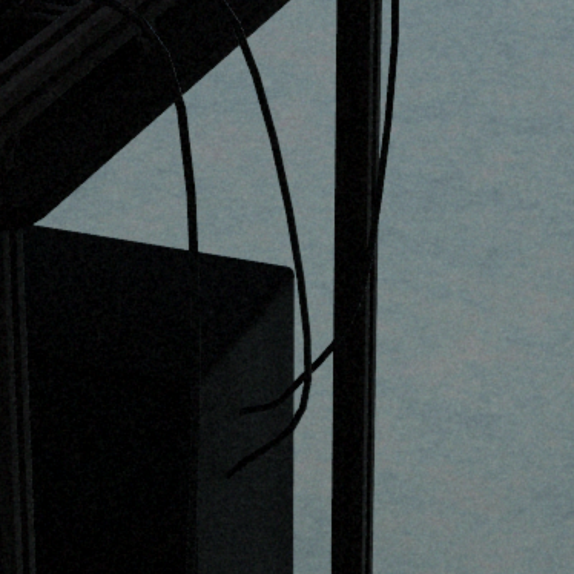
[request] How far from the camera would you say the spot at x=385, y=131 is in meters? Tell me briefly.
[reply] 1.67 m, roughly.
[request] Checking: how far is the spot at x=356, y=547 from my camera right now in meters? Tell me briefly.
[reply] Depth: 1.89 m.
[request] Okay, how far behind the spot at x=148, y=17 does the spot at x=152, y=401 sit in meters? Tell me briefly.
[reply] It's 0.23 m farther away.
[request] Guess how far the spot at x=370, y=367 is from the lens. In meters, please. Tell me briefly.
[reply] Roughly 1.85 m from the viewpoint.
[request] Along the viewing direction, how far away is the spot at x=42, y=551 in meters? Tell me briefly.
[reply] It's about 1.75 m away.
[request] Say the depth of the spot at x=109, y=384. In meters, please. Tell me briefly.
[reply] 1.69 m.
[request] Tell me how far it is between the spot at x=42, y=551 and the spot at x=152, y=401. In meters, please. Tell me briefly.
[reply] I'd say 0.13 m.
[request] need distance the spot at x=148, y=17 to the spot at x=370, y=367
In meters, please. Tell me briefly.
[reply] They're about 0.45 m apart.
